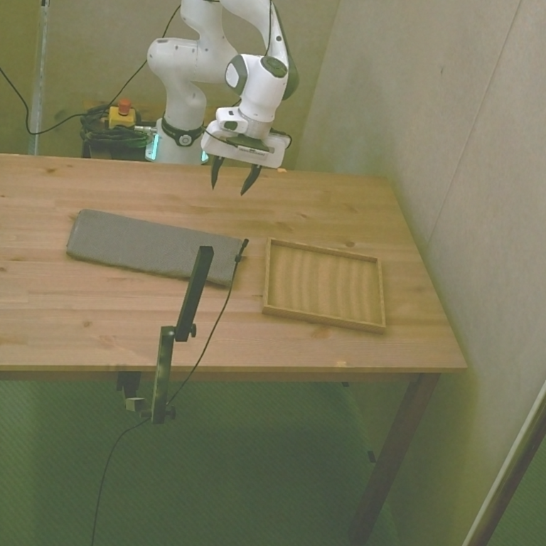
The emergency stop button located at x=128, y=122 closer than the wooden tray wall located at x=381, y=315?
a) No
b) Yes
a) No
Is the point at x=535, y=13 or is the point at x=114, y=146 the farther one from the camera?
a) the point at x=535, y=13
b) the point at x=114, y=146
b) the point at x=114, y=146
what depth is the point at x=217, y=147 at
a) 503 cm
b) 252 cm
b) 252 cm
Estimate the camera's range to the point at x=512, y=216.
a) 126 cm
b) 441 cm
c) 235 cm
c) 235 cm
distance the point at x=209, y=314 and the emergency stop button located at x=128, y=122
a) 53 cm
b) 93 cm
b) 93 cm
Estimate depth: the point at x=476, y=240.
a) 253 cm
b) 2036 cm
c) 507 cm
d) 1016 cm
a) 253 cm
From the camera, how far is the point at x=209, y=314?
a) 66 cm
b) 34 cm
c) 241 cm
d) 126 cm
c) 241 cm
